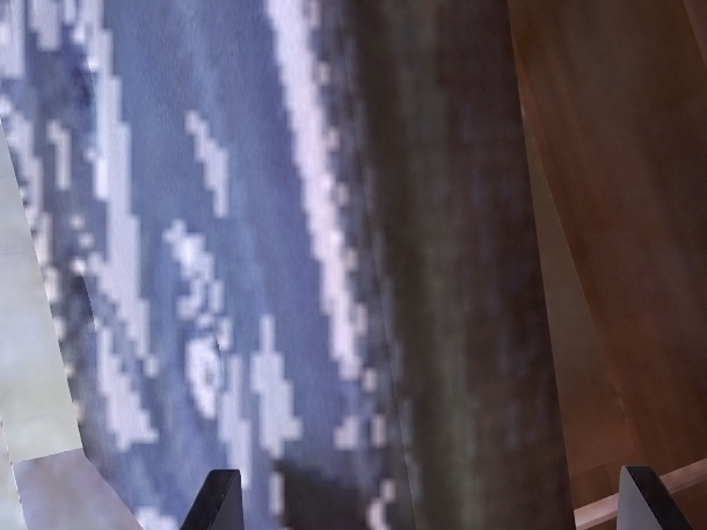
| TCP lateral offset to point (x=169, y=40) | Left by 61 mm |
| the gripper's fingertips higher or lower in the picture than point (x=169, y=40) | Lower |
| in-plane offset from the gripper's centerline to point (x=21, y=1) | Left by 169 mm, up by 127 mm |
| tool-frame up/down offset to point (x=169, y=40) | Up by 102 mm |
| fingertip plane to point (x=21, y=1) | 187 mm |
